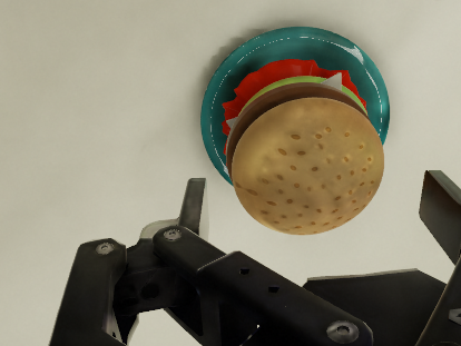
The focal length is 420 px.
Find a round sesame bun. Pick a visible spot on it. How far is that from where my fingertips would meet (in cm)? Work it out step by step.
Where the fingertips would meet: at (313, 182), depth ≈ 17.3 cm
Round sesame bun: at (277, 185), depth ≈ 16.2 cm
Ahead = object depth − fingertip depth = 16.2 − 17.3 = -1.1 cm
Right of the fingertips ≈ -1.6 cm
Down from the fingertips ≈ 0.0 cm
Total distance = √(ahead² + right² + down²) = √((-1.1)² + (-1.6)² + 0.0²) = 1.9 cm
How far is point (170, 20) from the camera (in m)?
0.204
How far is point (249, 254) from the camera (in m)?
0.263
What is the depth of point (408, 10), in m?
0.205
